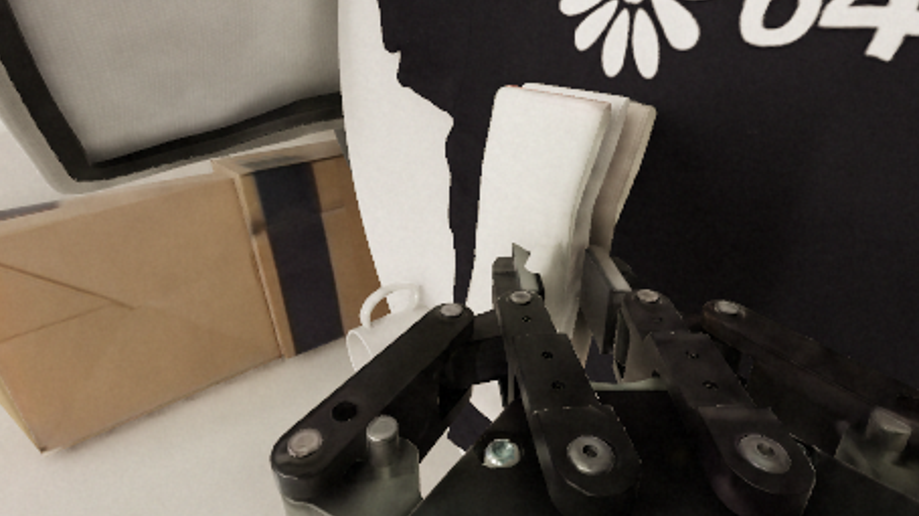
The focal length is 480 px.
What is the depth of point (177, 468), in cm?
105.7
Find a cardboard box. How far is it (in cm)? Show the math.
Position in the image: (183, 310)
Opposite edges: (67, 198), (156, 410)
Size in pixels = √((156 - 67)² + (410 - 198)²) = 230 px
Physical size ≈ 55.5 cm
Distance = focal length × physical size / size in pixels = 480 × 55.5 / 230 = 115.8 cm
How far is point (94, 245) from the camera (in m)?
1.071
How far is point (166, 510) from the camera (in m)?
0.957
